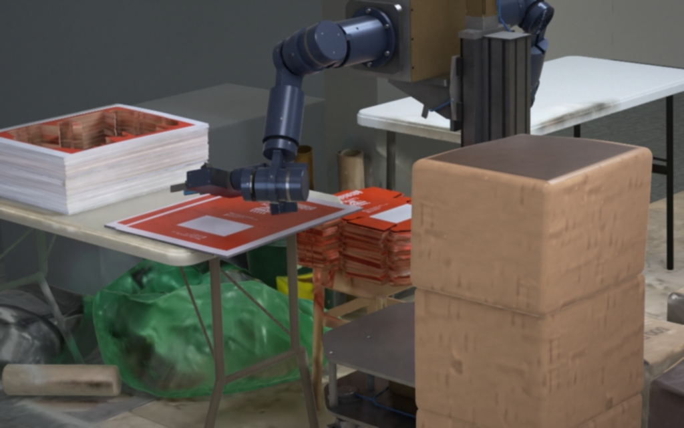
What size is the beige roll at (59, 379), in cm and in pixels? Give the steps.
True span ≈ 35.3 cm
Opposite edges: (2, 379), (121, 380)
Span in pixels = √((121 − 2)² + (380 − 379)²) = 119 px
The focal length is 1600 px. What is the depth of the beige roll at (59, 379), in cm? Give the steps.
Distance from the camera = focal length × true span ÷ span in pixels = 1600 × 35.3 ÷ 119 = 474.6 cm
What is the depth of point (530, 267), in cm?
302.4
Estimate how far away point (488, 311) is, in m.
3.127
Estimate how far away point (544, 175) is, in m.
3.016
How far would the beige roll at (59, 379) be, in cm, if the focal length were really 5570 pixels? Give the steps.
Distance from the camera = focal length × true span ÷ span in pixels = 5570 × 35.3 ÷ 119 = 1652.3 cm
